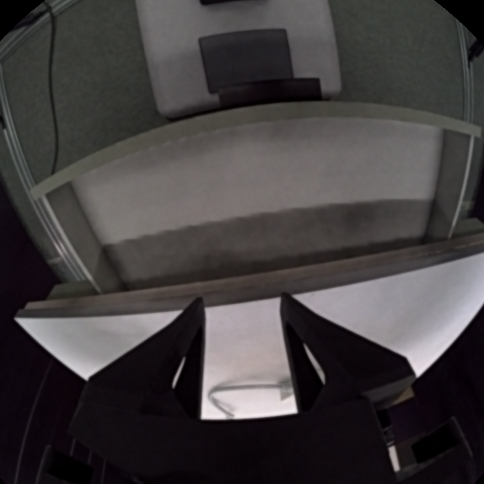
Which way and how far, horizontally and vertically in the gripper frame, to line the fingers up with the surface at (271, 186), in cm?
3.4 cm right / 3.8 cm up
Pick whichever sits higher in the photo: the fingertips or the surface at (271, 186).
the surface at (271, 186)
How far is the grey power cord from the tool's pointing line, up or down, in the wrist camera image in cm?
20.2 cm down
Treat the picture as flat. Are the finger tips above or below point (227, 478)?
above
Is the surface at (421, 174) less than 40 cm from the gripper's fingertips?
yes
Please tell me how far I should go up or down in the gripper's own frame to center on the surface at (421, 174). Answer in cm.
7.3 cm up
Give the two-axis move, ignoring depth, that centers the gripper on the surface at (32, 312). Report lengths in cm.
28.3 cm left / 8.7 cm down
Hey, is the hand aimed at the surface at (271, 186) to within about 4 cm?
no
